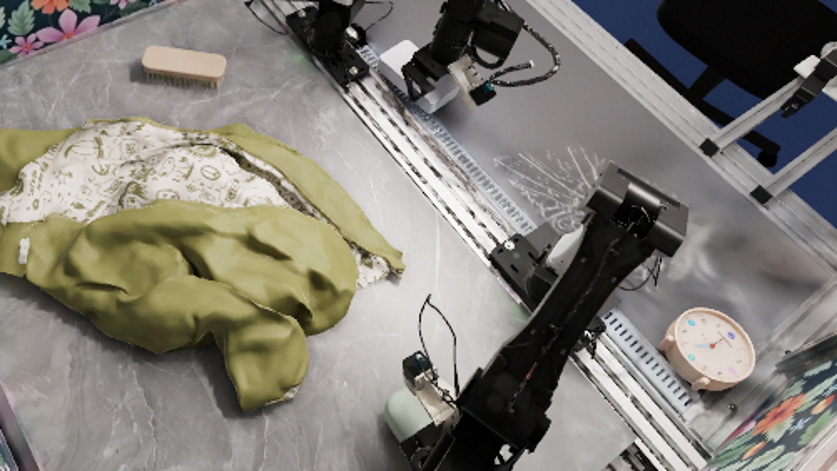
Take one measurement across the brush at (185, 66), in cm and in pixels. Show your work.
Real span ~ 15.1 cm
Edges: (142, 60), (225, 72)
Span in pixels = sqrt((225 - 142)**2 + (72 - 60)**2) = 84 px
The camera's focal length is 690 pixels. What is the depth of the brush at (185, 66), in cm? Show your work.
Distance from the camera = focal length * real span / span in pixels = 690 * 15.1 / 84 = 124.0 cm
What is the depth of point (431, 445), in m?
0.83
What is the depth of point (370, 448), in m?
0.95
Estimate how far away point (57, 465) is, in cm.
90.1
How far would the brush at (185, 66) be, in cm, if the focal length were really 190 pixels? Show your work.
Distance from the camera = focal length * real span / span in pixels = 190 * 15.1 / 84 = 34.2 cm
